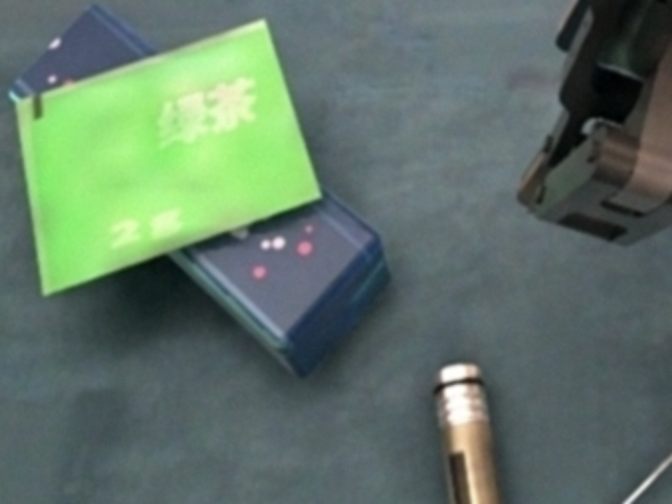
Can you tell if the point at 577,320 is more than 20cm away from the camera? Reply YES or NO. YES
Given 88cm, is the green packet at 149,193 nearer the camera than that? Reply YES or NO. YES
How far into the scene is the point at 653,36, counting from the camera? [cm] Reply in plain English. It's about 20.0cm away.
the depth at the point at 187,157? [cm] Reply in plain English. Roughly 37.8cm.
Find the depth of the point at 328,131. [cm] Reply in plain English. I'd say 42.6cm.
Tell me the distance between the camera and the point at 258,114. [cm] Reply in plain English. I'd estimate 38.1cm.
